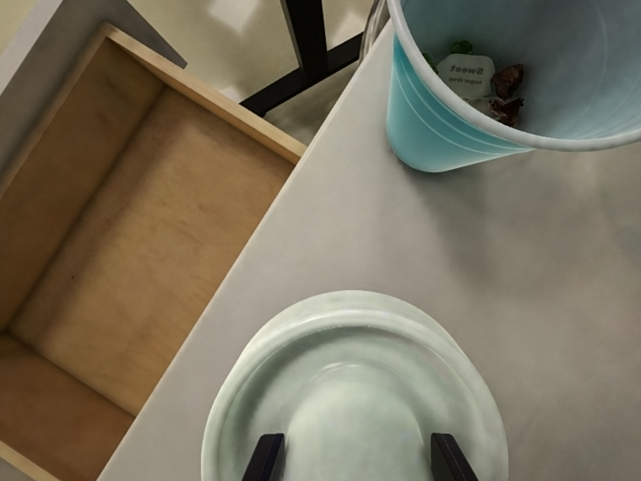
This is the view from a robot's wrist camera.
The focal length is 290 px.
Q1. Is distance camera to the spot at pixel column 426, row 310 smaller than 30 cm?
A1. Yes.

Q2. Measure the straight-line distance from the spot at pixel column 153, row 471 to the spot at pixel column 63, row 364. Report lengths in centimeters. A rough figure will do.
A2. About 28 cm.

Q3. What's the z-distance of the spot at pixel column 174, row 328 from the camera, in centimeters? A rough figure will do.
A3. About 38 cm.

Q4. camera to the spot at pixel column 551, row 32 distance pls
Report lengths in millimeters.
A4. About 109 mm.

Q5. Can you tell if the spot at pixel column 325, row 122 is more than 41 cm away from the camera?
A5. No.

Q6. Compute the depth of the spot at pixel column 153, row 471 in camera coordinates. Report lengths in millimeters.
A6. About 209 mm.

